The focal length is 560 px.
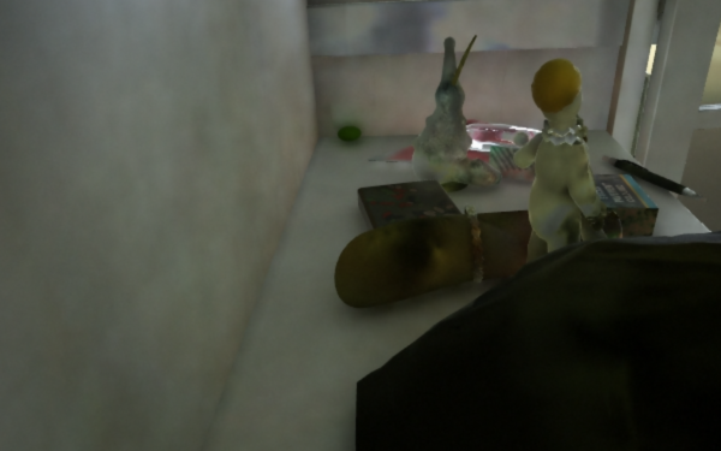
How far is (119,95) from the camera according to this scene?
23.3 cm

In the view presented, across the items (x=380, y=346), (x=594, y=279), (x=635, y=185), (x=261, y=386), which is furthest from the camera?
(x=635, y=185)

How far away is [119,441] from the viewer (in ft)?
0.748

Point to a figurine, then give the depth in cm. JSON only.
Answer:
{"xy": [552, 221], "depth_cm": 36.5}

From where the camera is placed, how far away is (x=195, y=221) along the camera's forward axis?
317 millimetres

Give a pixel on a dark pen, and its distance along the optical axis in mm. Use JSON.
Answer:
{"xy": [656, 179], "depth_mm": 597}

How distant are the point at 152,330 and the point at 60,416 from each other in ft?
0.238

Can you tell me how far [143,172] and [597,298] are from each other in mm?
220

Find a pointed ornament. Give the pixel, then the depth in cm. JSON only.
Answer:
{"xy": [435, 162], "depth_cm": 59.2}

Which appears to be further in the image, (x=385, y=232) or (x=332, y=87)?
(x=332, y=87)

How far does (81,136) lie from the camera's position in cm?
20.5

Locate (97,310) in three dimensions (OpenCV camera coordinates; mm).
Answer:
(-101, 33, 214)

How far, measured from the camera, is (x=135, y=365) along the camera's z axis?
0.242 meters

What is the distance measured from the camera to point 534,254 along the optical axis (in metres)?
0.406

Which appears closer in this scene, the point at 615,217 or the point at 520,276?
the point at 520,276

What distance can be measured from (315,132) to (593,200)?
0.488m

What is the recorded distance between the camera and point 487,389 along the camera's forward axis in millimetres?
265

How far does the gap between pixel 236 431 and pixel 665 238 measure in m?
0.276

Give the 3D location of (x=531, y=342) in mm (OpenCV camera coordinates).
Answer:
(81, 55, 262)

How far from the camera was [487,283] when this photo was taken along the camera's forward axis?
1.489ft
